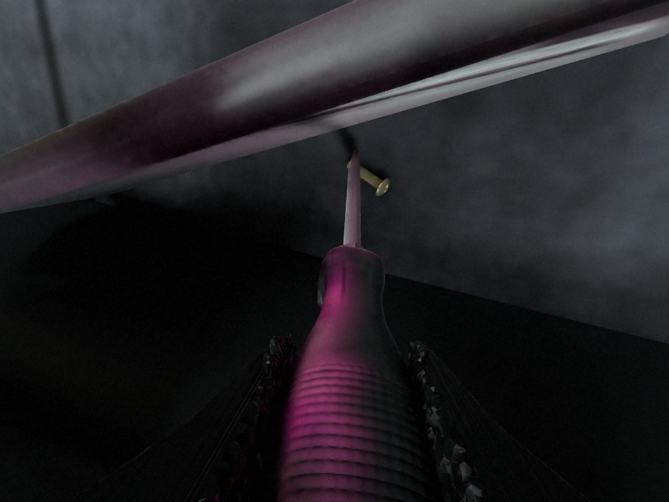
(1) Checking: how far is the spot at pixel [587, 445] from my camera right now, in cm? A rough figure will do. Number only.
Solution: 18
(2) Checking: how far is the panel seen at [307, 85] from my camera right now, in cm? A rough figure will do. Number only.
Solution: 11
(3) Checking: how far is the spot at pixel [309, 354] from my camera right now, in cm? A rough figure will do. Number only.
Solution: 9
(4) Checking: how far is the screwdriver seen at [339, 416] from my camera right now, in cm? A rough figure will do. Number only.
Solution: 7
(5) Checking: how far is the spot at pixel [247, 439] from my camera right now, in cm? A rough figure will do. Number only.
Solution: 6
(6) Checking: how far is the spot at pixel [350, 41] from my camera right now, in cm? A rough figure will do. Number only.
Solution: 10
